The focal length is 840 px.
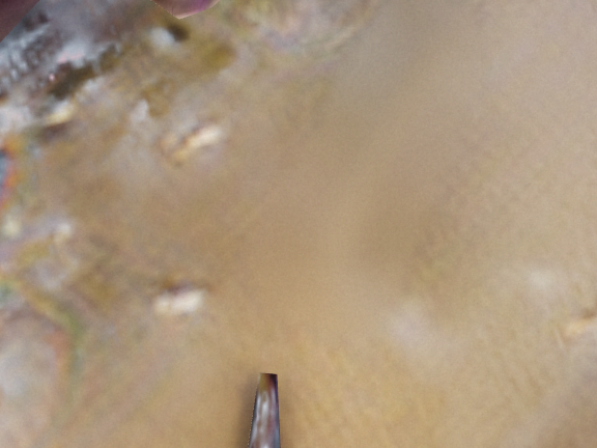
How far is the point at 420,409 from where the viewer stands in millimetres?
122

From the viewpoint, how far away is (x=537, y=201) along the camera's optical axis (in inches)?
5.10

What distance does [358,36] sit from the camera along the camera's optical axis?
0.447 feet

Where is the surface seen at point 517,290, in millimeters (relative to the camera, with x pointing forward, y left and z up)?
(126, -33, -10)

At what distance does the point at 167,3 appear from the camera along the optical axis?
9.7cm

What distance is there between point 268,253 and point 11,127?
4.5cm

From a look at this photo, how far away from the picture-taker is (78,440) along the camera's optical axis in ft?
0.39

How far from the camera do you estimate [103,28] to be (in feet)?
0.45

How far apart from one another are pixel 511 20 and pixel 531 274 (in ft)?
0.14

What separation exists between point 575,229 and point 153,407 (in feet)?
0.23

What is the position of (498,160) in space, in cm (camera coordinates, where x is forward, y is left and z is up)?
(13.1, -3.1, 1.0)

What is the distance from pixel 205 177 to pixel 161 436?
0.128 ft

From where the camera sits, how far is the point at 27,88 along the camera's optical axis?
0.438ft

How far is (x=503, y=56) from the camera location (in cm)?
13.6

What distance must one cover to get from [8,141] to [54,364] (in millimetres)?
36

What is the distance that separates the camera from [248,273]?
0.13 m

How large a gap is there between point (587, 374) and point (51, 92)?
0.305 ft

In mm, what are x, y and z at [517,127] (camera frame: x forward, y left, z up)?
(133, -35, 15)
